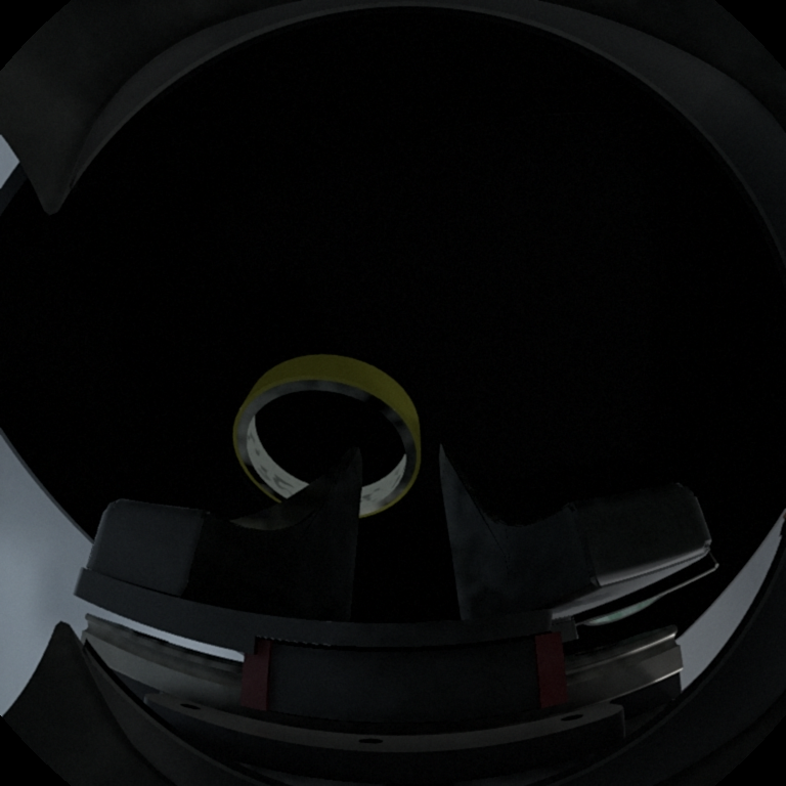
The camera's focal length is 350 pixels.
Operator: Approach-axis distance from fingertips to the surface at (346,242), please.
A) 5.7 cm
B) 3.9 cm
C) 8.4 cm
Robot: B
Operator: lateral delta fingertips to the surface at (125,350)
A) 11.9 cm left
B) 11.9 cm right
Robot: A
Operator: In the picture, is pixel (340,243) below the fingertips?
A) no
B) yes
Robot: A
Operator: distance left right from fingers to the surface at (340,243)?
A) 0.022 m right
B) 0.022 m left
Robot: B
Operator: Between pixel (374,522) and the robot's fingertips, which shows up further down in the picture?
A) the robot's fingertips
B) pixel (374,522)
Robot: B
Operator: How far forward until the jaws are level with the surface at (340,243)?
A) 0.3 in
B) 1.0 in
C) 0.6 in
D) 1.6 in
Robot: D
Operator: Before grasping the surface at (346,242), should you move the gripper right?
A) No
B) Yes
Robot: A
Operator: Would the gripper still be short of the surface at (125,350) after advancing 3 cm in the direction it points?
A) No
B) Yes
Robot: A
